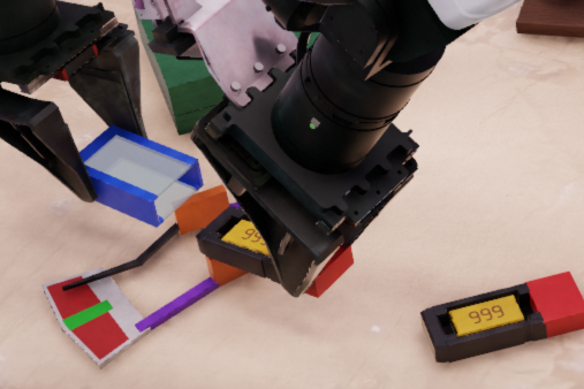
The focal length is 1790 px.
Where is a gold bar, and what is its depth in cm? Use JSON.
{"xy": [459, 320], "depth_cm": 105.3}
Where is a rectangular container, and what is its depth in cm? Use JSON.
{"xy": [543, 304], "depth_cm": 105.1}
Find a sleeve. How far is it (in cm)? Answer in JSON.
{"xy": [123, 166], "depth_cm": 111.6}
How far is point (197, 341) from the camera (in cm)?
109.1
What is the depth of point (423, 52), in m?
0.817
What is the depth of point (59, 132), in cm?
108.6
